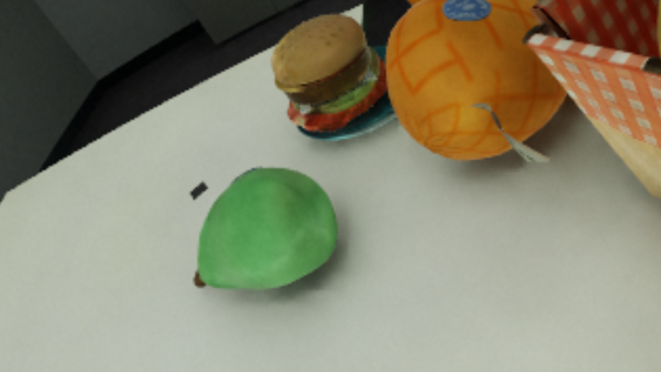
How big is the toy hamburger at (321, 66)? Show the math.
True size ≈ 7.1 cm
Edges: (297, 27), (353, 117)
Apparent size = √((353 − 297)² + (117 − 27)²) = 106 px
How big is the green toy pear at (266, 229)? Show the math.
True size ≈ 7.0 cm
Edges: (203, 224), (337, 235)
Apparent size = √((337 − 203)² + (235 − 224)²) = 134 px
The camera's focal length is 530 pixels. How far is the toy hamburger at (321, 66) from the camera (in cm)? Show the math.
Distance from the camera = focal length × true size ÷ apparent size = 530 × 7.1 ÷ 106 = 35.5 cm
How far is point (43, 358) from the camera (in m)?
0.336
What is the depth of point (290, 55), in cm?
33.2
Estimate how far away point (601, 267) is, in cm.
19.9
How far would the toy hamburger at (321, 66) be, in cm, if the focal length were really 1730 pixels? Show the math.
Distance from the camera = focal length × true size ÷ apparent size = 1730 × 7.1 ÷ 106 = 115.9 cm
